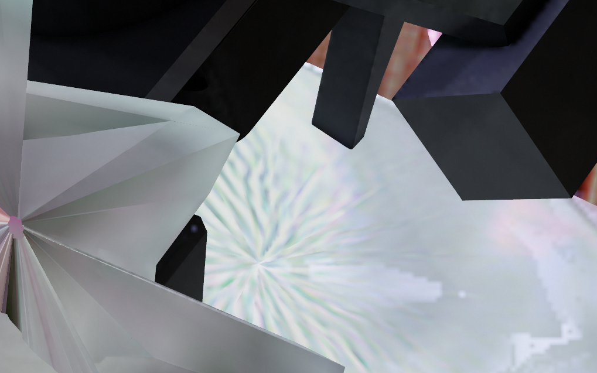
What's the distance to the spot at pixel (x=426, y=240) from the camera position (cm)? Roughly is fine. 55 centimetres
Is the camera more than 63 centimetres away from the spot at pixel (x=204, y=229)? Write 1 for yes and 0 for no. 0
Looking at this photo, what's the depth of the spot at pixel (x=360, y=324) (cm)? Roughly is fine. 54 centimetres
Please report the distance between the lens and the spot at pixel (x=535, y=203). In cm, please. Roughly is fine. 55 centimetres
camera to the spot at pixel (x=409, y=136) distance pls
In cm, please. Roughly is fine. 56 centimetres
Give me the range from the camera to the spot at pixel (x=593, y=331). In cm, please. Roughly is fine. 54 centimetres
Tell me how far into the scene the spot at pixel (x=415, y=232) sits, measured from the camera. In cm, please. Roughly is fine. 55 centimetres
